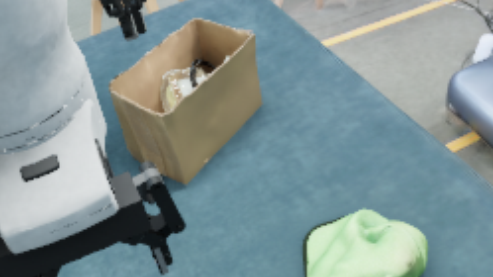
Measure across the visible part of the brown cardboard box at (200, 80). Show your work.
True size ≈ 29.1 cm
Opposite edges: (129, 152), (251, 30)
Size in the image = √((251 - 129)² + (152 - 30)²) = 173 px
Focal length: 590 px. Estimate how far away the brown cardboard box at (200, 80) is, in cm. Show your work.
Distance from the camera = focal length × true size / size in the image = 590 × 29.1 / 173 = 99.2 cm
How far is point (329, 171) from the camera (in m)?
0.947
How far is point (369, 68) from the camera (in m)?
2.405
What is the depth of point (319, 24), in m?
2.685
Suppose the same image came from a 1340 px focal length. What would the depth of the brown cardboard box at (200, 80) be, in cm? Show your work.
Distance from the camera = focal length × true size / size in the image = 1340 × 29.1 / 173 = 225.4 cm
